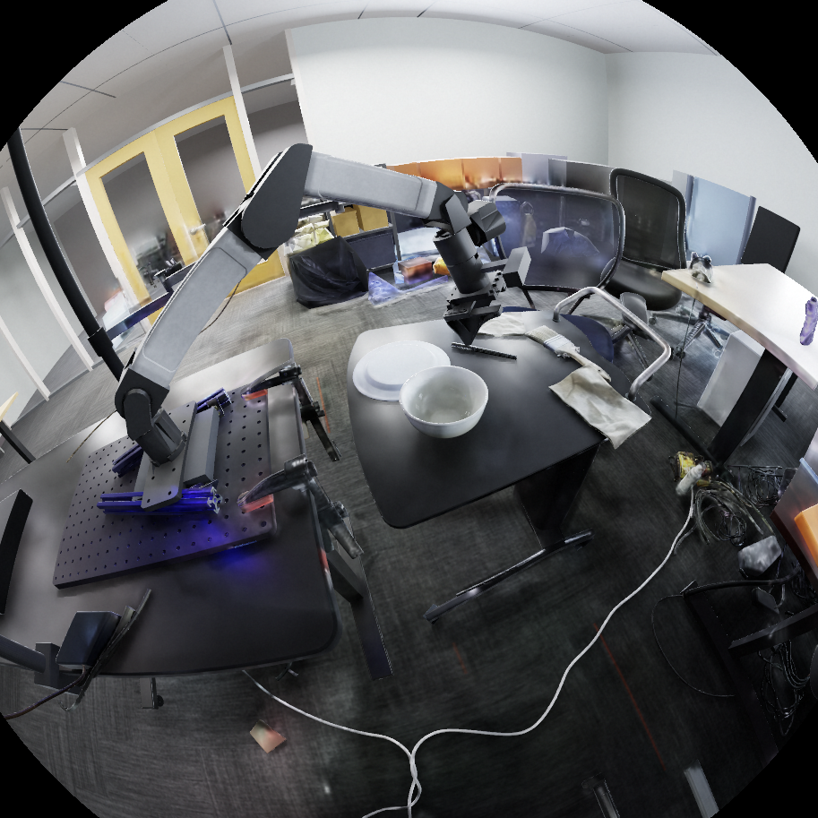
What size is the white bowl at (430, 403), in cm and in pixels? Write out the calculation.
Real size ≈ 12.7 cm
Edges: (399, 401), (487, 401)
Size in the image = 487 - 399 = 88 px
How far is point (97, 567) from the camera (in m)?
0.319
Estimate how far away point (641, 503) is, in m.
1.068
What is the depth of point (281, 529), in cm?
35.5
